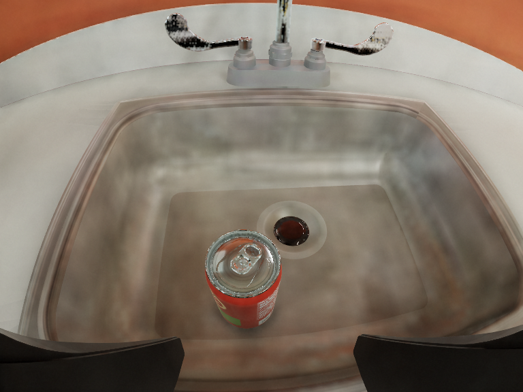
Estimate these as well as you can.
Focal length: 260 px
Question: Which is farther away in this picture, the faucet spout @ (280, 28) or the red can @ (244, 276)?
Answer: Of the pair the faucet spout @ (280, 28) and the red can @ (244, 276), the one farther out is the faucet spout.

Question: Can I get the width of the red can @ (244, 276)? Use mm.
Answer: The red can @ (244, 276) is roughly 52 millimetres across.

